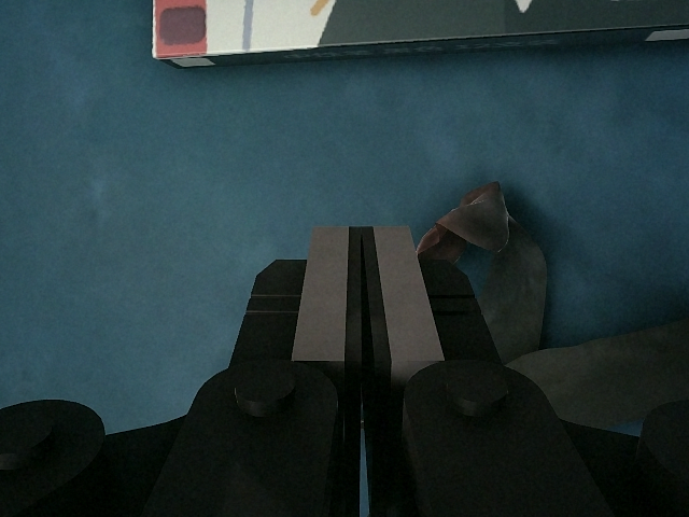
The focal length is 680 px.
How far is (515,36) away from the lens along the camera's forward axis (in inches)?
6.79

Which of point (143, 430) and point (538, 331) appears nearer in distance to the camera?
point (143, 430)

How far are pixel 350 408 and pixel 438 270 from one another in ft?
0.099

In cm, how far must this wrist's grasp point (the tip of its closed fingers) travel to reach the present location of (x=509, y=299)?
10.5

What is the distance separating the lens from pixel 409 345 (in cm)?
6.7

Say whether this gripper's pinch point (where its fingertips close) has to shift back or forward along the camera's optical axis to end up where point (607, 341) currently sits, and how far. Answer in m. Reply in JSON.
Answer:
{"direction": "forward", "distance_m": 0.076}

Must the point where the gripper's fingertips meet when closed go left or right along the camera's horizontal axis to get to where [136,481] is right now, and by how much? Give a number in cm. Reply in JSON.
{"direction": "left", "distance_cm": 1.9}

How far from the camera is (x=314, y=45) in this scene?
183 millimetres

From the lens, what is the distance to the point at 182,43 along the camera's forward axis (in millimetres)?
190

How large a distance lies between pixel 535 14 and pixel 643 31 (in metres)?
0.027

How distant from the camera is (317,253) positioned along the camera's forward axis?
0.283 feet

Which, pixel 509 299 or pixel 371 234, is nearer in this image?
pixel 371 234

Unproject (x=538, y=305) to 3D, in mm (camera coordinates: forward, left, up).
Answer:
(190, -54, -13)

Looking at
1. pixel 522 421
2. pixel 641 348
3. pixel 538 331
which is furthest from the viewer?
pixel 538 331

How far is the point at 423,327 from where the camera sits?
0.228ft

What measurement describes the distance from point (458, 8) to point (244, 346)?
5.14 inches

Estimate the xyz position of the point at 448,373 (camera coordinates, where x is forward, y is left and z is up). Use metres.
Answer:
(0.061, -0.009, -0.010)

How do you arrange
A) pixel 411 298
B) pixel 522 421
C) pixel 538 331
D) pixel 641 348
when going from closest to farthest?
1. pixel 522 421
2. pixel 411 298
3. pixel 641 348
4. pixel 538 331

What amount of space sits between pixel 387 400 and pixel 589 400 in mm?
127

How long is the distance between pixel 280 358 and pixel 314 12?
0.439 ft

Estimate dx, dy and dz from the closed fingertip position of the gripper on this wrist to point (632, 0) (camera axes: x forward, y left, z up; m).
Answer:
(0.070, -0.068, 0.070)

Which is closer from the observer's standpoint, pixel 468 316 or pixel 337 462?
pixel 337 462

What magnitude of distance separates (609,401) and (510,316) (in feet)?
0.110

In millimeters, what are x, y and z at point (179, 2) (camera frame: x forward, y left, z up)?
(190, 46, 71)

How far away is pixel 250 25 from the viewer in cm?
18.6

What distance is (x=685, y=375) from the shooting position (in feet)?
0.569

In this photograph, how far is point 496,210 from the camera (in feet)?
0.563
